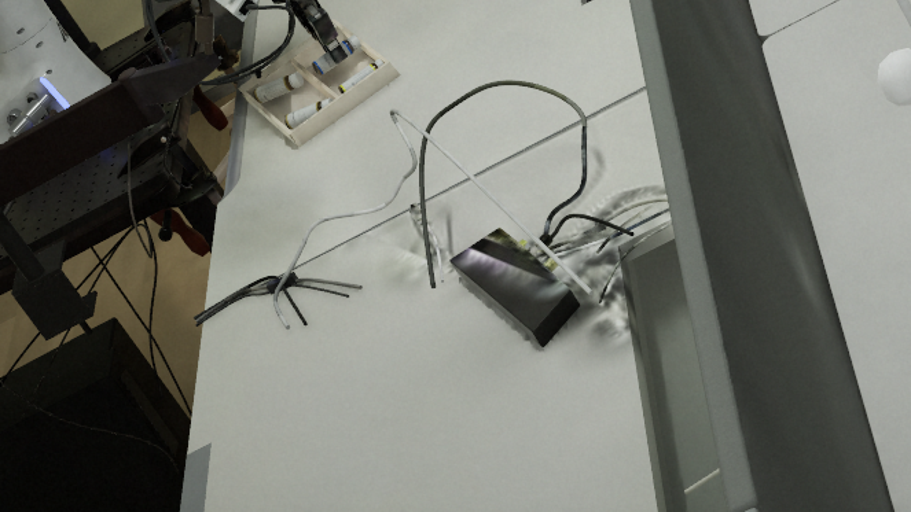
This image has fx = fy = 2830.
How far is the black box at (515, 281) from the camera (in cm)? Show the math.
True size ≈ 7.6 cm
Opposite edges: (495, 305), (536, 258)
Apparent size = √((536 − 495)² + (305 − 258)²) = 62 px
Depth = focal length × true size ÷ apparent size = 2830 × 7.6 ÷ 62 = 346.9 cm
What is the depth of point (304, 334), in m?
3.553
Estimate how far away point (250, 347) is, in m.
3.599
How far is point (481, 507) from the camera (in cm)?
299.5
